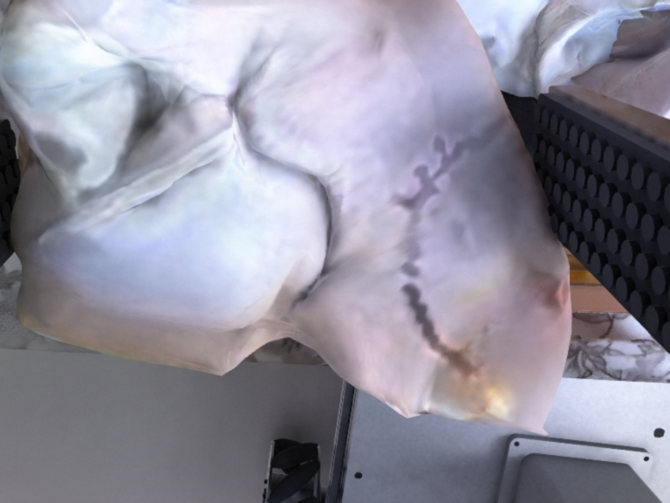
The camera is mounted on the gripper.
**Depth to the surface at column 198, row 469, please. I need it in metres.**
Approximately 1.228 metres.

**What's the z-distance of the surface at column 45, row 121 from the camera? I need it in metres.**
About 0.087 metres.

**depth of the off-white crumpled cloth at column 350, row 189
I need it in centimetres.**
Its depth is about 10.2 centimetres.

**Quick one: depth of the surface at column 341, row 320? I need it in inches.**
Roughly 4.2 inches.

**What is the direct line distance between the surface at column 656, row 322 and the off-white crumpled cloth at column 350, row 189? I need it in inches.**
They're about 1.7 inches apart.

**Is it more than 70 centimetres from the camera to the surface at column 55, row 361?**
Yes.

